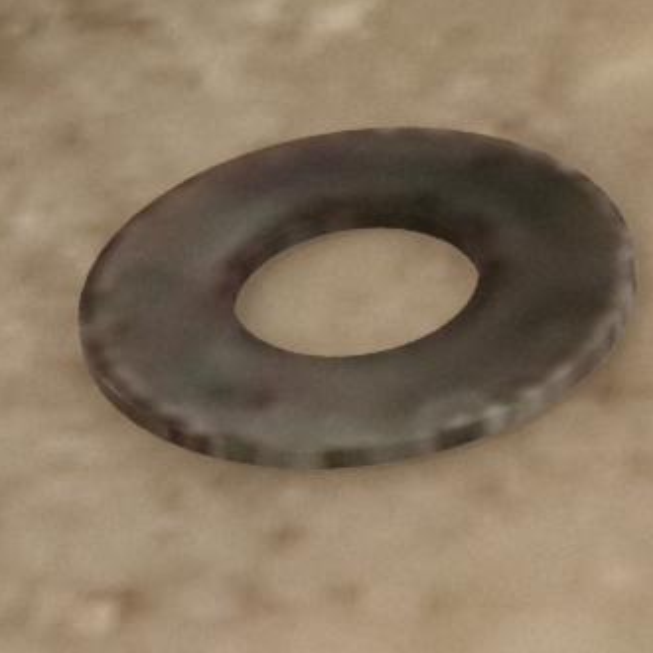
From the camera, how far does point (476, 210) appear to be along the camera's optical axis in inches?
20.74

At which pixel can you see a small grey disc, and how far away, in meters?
(502, 354), 0.506 meters

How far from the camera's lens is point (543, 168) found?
531 millimetres

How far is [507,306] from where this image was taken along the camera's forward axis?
51.2 cm

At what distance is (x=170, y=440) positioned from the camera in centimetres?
50.4

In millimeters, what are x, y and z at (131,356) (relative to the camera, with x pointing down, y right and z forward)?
(3, -19, 514)

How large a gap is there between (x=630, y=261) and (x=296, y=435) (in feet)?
0.13

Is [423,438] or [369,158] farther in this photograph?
[369,158]

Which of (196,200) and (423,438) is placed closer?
(423,438)

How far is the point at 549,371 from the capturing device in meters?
0.50

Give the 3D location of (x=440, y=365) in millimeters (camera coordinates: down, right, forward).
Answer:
(4, 11, 506)

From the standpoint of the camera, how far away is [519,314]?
20.12 inches

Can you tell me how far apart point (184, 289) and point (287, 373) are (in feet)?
0.06

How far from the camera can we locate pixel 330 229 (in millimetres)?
530

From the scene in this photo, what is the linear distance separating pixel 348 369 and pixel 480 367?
0.043 feet

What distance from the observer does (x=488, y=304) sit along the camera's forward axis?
1.683ft

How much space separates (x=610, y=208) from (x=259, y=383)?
0.141 ft
